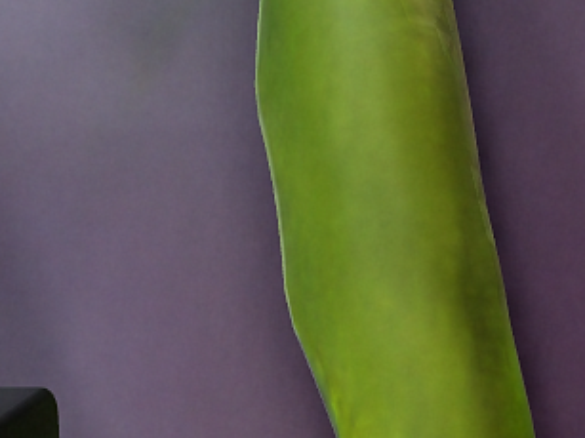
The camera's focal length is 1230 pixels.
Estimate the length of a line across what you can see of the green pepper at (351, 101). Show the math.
Real span ≈ 2.8 cm
Endpoints: (259, 119), (466, 79)
Span in the image = sqrt((466 - 259)^2 + (119 - 79)^2) = 211 px
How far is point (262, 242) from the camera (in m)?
0.169
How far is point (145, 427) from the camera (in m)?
0.161
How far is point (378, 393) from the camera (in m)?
0.140
